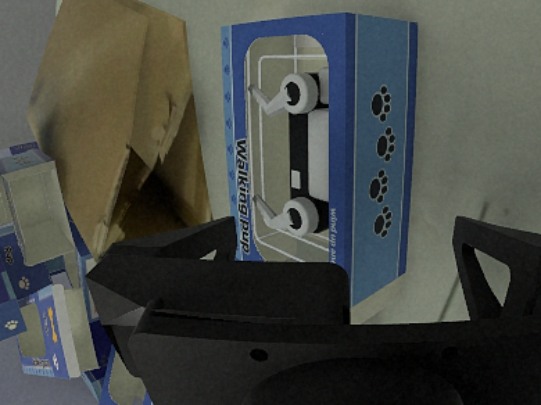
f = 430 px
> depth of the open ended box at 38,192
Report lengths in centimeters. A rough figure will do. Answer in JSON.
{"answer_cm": 62}
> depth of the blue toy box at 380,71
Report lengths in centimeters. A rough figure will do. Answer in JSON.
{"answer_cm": 23}
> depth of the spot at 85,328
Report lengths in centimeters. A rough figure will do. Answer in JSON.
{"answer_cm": 57}
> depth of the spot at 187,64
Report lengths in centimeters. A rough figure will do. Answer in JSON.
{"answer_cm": 46}
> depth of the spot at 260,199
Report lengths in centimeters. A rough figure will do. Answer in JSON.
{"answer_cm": 31}
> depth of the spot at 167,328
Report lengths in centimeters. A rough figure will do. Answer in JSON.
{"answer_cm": 9}
